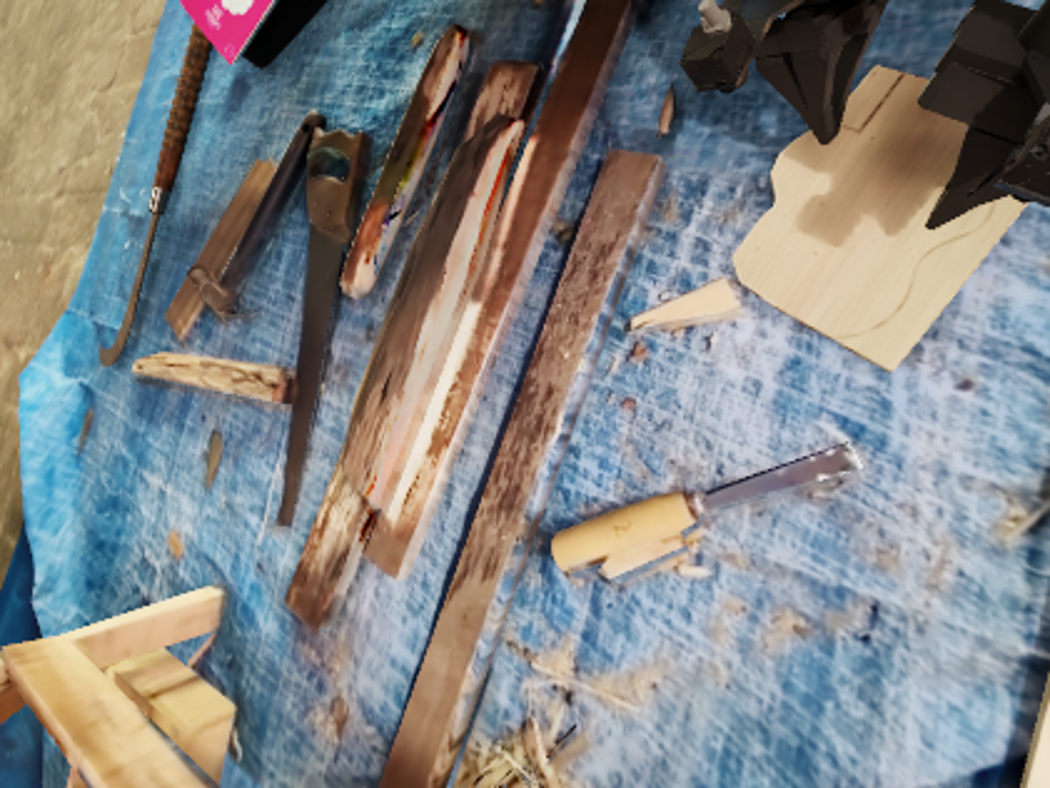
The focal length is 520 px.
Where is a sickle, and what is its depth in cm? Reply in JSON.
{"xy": [190, 98], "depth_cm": 86.9}
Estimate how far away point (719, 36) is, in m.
0.255
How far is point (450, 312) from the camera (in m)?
0.493
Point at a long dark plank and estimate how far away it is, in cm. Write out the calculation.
Location: (574, 332)
Edge pixels: (488, 476), (548, 497)
Size in the image = √((548 − 488)² + (497 − 476)²) = 64 px
True size ≈ 5.7 cm
Distance from the camera = focal length × true size / size in the image = 520 × 5.7 / 64 = 46.3 cm
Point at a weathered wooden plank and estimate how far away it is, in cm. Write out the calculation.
Location: (420, 325)
Edge pixels: (359, 489), (500, 112)
Size in the image = √((500 − 359)² + (489 − 112)²) = 403 px
True size ≈ 38.6 cm
Distance from the camera = focal length × true size / size in the image = 520 × 38.6 / 403 = 49.8 cm
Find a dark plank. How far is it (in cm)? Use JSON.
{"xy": [527, 188], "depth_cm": 49.9}
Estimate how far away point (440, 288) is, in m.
0.492
